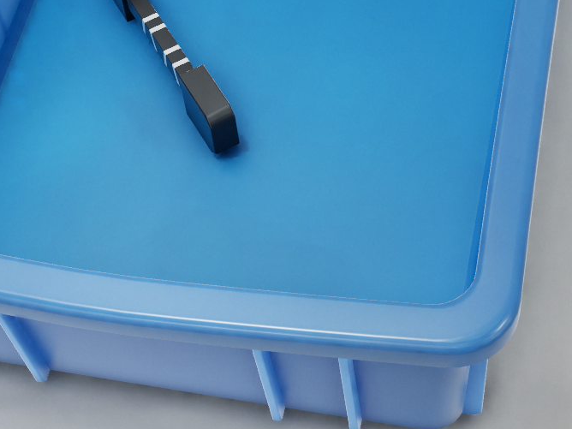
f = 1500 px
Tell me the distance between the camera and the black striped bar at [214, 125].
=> Roughly 0.417 m.
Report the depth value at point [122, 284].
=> Somewhere near 0.327 m.
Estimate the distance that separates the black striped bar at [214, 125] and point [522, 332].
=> Around 0.101 m.
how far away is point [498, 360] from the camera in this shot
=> Roughly 0.391 m from the viewpoint.
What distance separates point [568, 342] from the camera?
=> That's 0.392 m.
